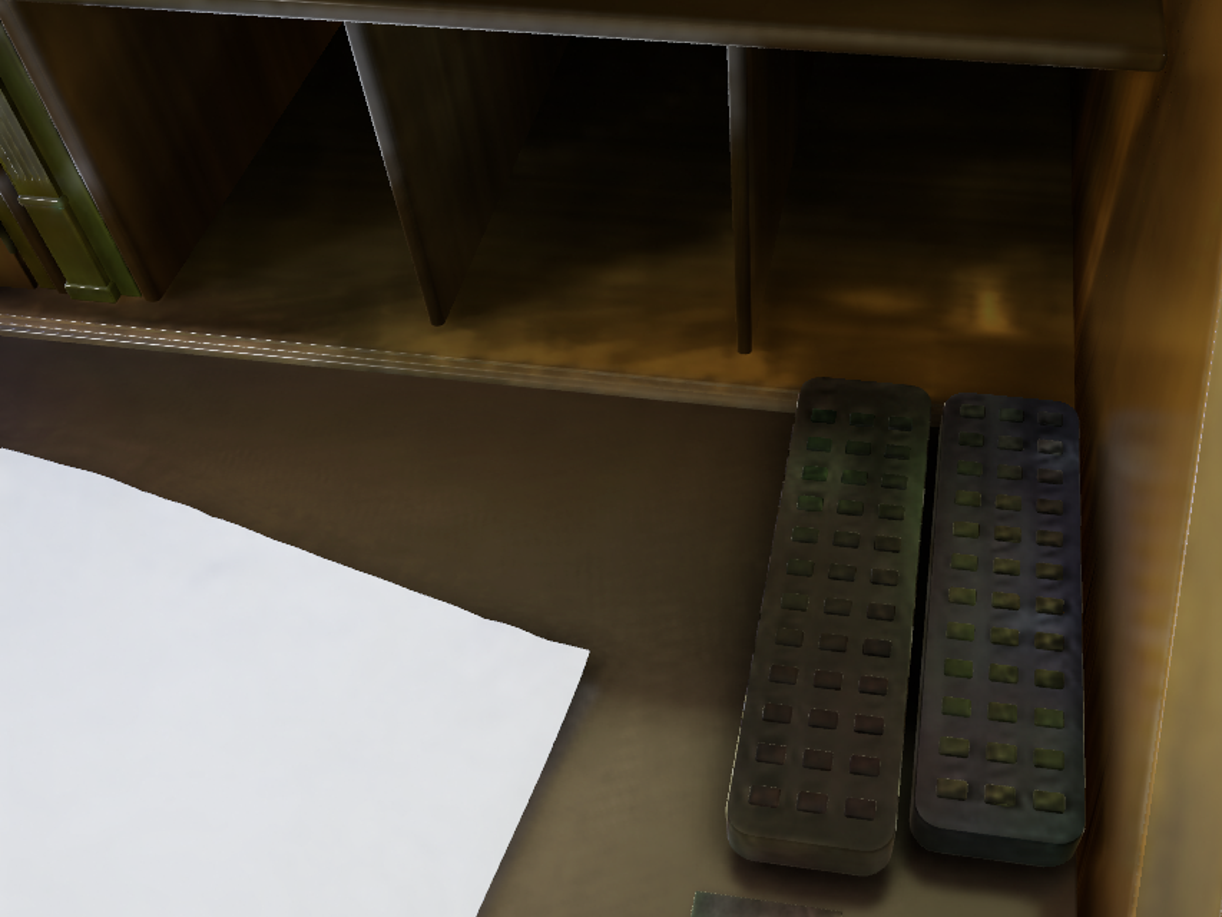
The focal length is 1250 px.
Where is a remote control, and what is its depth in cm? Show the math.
Location: (833, 548)
Opposite edges: (759, 618), (912, 632)
Size in the image = √((912 − 759)² + (632 − 618)²) = 154 px
Physical size ≈ 4.6 cm
Distance from the camera = focal length × physical size / size in the image = 1250 × 4.6 / 154 = 37.3 cm
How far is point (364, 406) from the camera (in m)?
0.46
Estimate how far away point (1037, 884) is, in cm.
34.3
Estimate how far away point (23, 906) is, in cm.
34.3
